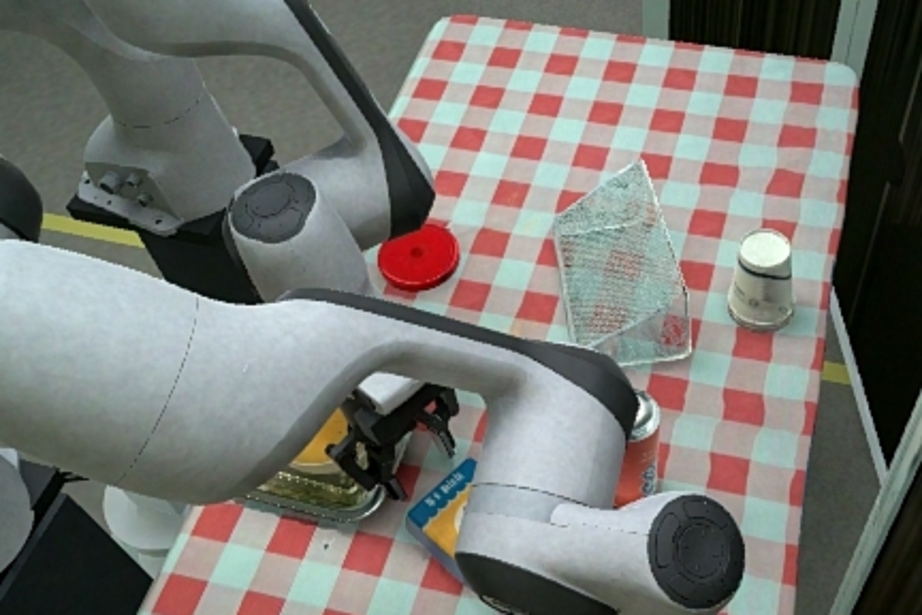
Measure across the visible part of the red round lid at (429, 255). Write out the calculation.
Physical span ≈ 9.7 cm
Edge pixels: (382, 277), (457, 243)
Span in the image = sqrt((457 - 382)^2 + (277 - 243)^2) = 82 px
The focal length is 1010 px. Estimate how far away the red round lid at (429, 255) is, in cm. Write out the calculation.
Distance from the camera = focal length * physical span / span in the image = 1010 * 9.7 / 82 = 119.5 cm
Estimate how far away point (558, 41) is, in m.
1.418
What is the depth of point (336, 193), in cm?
85.3
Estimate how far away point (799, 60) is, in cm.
136.0
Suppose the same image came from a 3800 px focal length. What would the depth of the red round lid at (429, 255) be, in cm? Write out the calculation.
Distance from the camera = focal length * physical span / span in the image = 3800 * 9.7 / 82 = 449.5 cm
